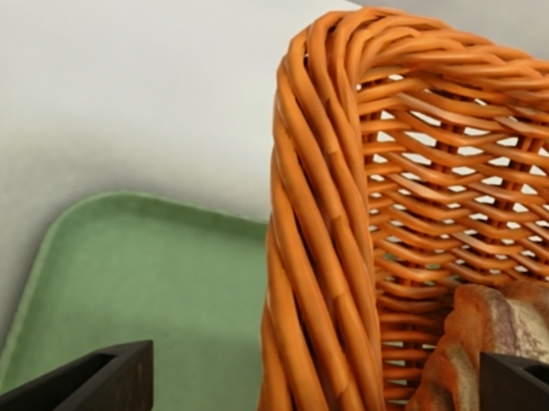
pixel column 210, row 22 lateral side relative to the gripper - Left
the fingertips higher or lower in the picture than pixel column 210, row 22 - Lower
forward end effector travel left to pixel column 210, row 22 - 289mm
